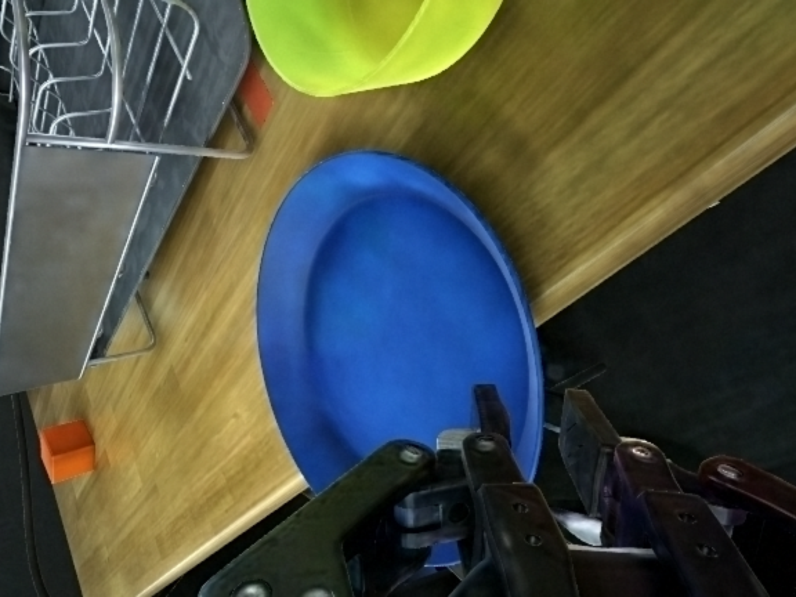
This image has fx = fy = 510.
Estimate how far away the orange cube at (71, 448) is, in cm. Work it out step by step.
True size ~ 7.3 cm
Endpoints: (41, 458), (93, 441)
Size in pixels = sqrt((93 - 41)**2 + (458 - 441)**2) = 55 px
Depth = focal length * true size / size in pixels = 510 * 7.3 / 55 = 67.7 cm
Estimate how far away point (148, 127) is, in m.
0.344
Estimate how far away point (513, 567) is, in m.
0.080
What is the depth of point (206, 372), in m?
0.406
